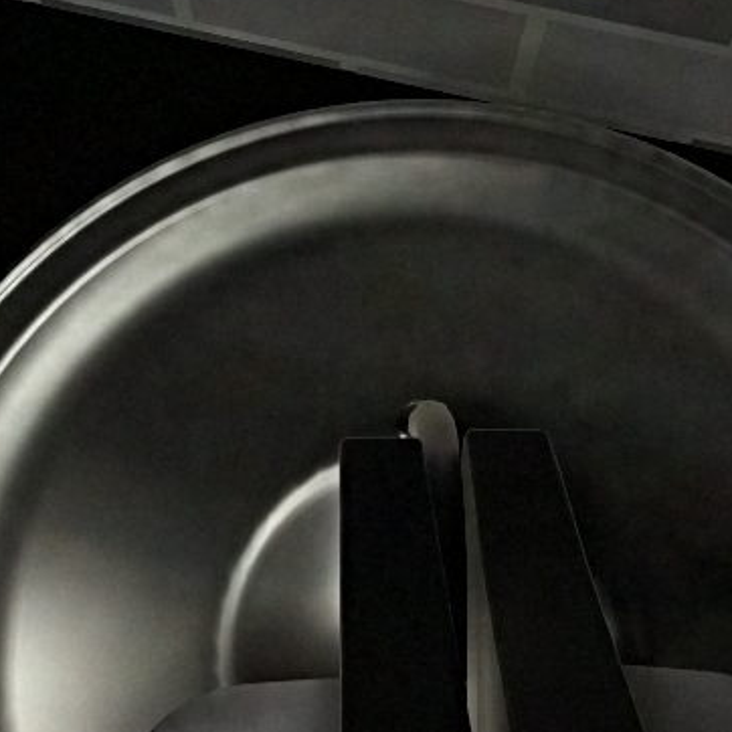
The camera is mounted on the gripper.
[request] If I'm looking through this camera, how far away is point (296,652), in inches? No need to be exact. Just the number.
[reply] 3
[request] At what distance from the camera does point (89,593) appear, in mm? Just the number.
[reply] 86
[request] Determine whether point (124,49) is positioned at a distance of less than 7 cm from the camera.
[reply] no
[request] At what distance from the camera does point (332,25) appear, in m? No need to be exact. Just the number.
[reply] 0.11
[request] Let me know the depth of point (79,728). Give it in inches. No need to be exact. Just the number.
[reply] 3
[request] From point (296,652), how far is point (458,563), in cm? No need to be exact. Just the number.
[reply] 3
